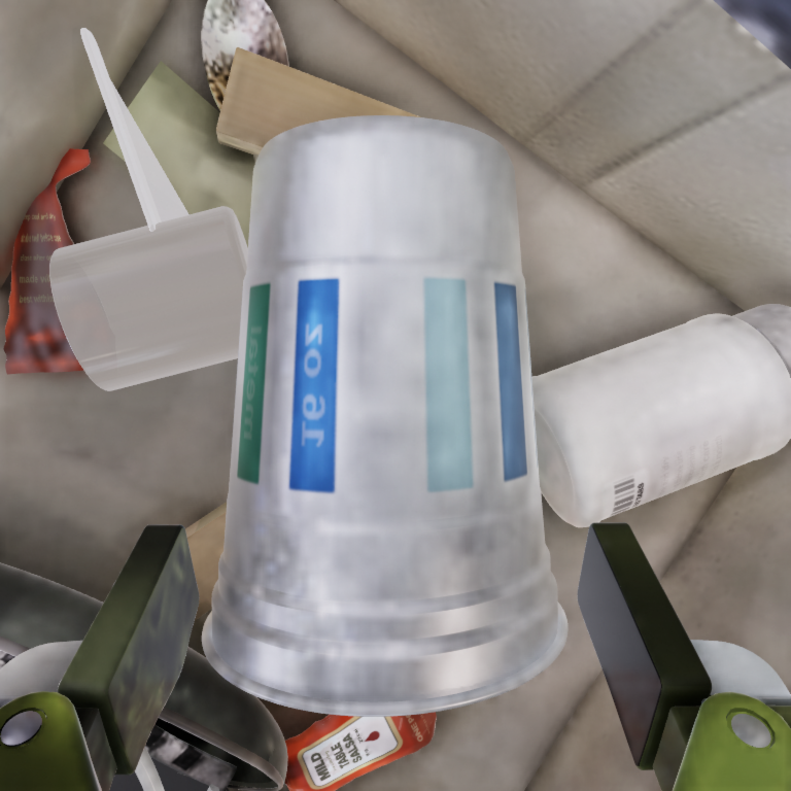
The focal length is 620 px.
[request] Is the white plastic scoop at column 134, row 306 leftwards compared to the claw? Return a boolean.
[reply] true
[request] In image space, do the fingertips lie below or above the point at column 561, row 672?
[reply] above
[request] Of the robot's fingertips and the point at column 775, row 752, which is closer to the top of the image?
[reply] the robot's fingertips
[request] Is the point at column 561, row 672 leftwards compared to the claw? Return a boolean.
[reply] false
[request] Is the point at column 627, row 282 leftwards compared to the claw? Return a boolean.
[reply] false
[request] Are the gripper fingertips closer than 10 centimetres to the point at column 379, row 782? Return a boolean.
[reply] false
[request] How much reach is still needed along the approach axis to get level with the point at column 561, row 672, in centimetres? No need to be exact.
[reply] 7 centimetres
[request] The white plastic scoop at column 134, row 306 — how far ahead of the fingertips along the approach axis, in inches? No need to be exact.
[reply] 2 inches
